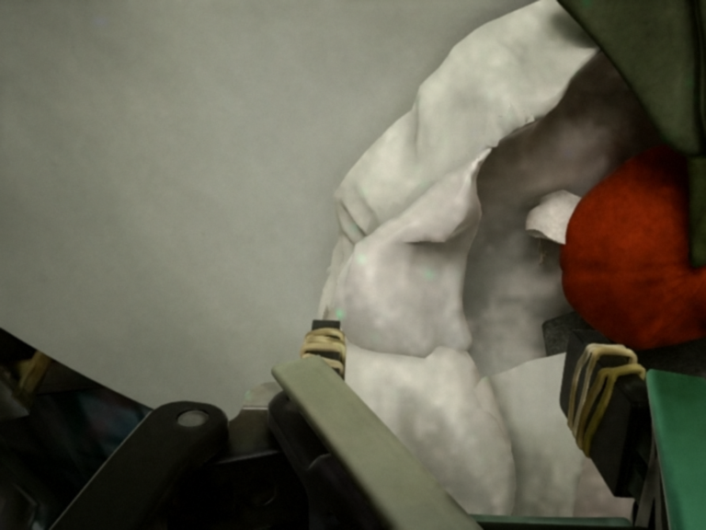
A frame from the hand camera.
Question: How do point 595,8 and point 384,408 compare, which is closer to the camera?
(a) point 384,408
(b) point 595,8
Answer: (b)

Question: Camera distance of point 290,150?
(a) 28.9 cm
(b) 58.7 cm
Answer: (a)

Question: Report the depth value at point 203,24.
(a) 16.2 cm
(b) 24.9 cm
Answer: (b)

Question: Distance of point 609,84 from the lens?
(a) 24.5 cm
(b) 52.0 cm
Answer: (a)

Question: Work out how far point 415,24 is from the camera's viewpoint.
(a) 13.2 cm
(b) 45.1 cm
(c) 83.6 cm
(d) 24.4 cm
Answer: (d)

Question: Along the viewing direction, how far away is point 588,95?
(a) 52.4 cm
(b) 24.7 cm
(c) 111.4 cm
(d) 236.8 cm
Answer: (b)

